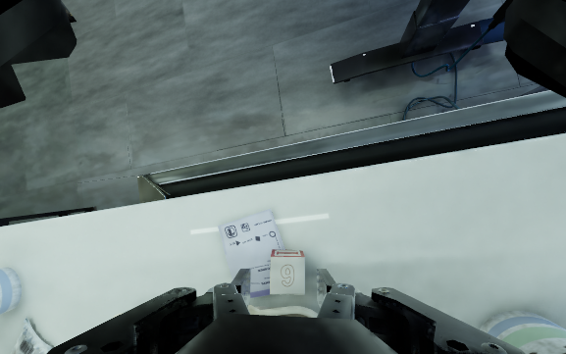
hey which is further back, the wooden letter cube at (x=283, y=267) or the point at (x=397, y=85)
The point at (x=397, y=85).
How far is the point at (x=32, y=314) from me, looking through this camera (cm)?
31.3 centimeters.
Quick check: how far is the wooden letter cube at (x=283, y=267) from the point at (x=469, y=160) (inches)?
6.8 inches.
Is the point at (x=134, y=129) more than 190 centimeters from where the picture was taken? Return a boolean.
False
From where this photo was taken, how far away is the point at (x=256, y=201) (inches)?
9.1 inches.
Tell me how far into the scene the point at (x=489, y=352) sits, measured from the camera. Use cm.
6.8 centimeters.
